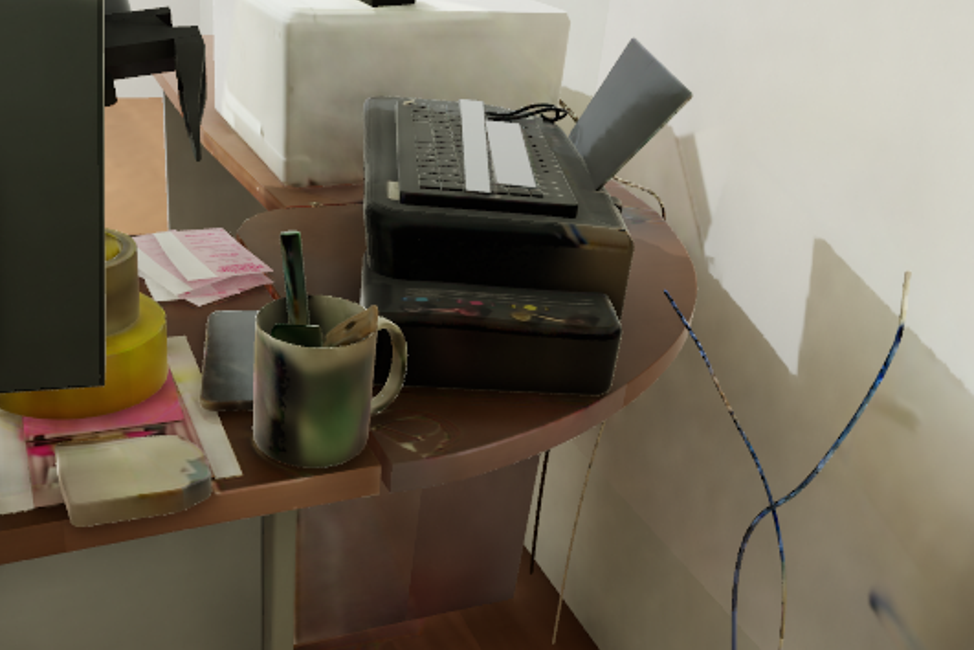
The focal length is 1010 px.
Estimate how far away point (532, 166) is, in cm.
90.6
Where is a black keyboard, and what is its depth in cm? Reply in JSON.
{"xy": [422, 149], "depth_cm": 91.2}
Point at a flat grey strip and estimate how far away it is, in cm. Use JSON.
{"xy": [516, 162], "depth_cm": 89.6}
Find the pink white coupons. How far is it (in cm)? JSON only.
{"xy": [151, 257], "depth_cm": 95.3}
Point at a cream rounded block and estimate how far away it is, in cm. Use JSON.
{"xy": [178, 472], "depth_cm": 63.0}
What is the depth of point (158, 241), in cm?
98.2
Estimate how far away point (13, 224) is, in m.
0.549
